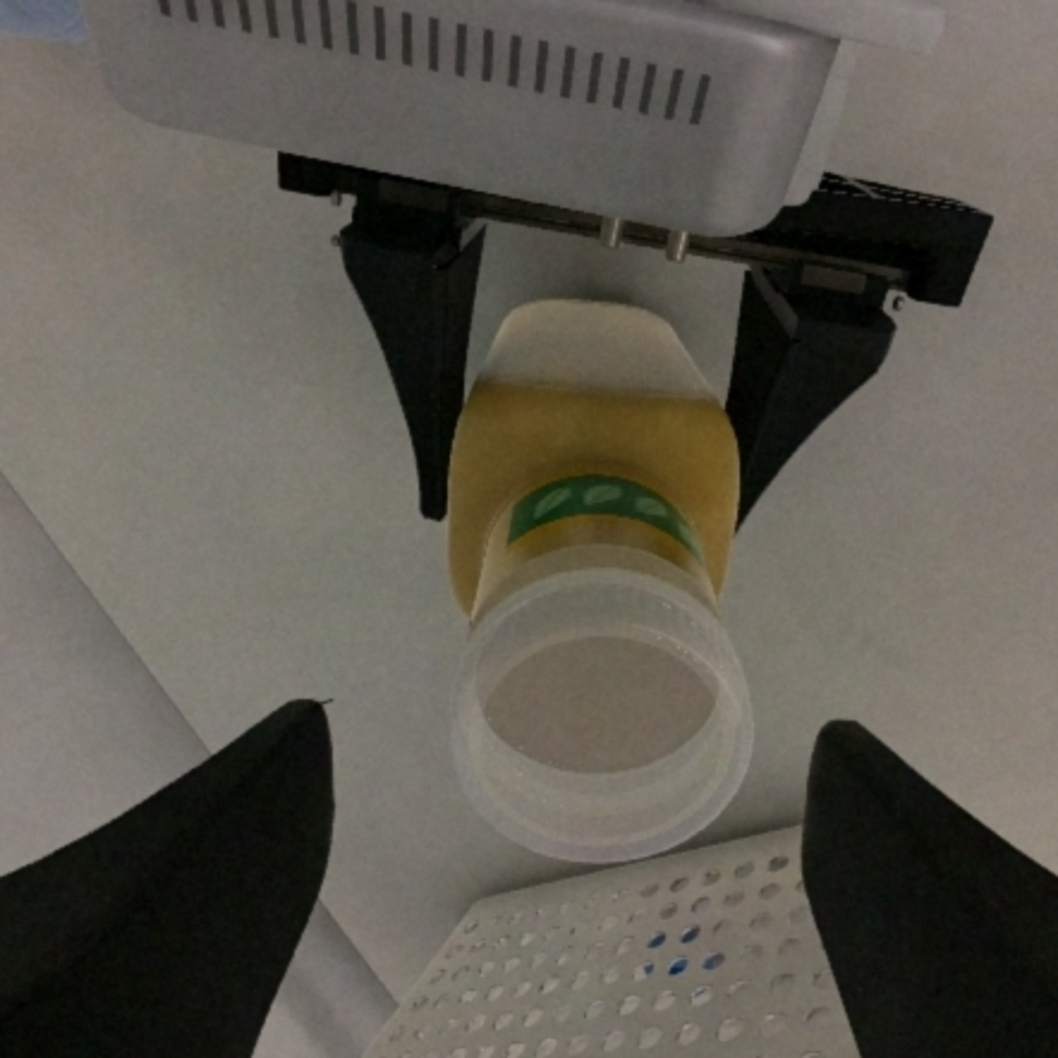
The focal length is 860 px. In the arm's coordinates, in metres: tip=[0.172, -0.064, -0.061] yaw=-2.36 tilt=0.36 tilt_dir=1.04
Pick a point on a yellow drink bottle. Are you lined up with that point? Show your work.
Yellow drink bottle: pixel (597, 391)
Spot straight below the gripper: (620, 684)
Gap right in the image ~ -0.024 m
Gap up in the image ~ 0.030 m
Image right, in the arm's axes = (cos(yaw), sin(yaw)) = (cos(-2.36), sin(-2.36)) = (-0.710, -0.704)
Image up, in the arm's axes = (-sin(yaw), cos(yaw)) = (0.704, -0.710)
Move = gap right * image right + gap up * image up = -0.024 * (-0.710, -0.704) + 0.030 * (0.704, -0.710) = (0.038, -0.004) m
Goal = tip + move = (0.172, -0.064) + (0.038, -0.004) = (0.210, -0.068) m
Distance to move = sqrt(0.038**2 + (-0.004)**2) = 0.038 m
Lined up (within 0.02 m)? 0.038 >= 0.02, so no
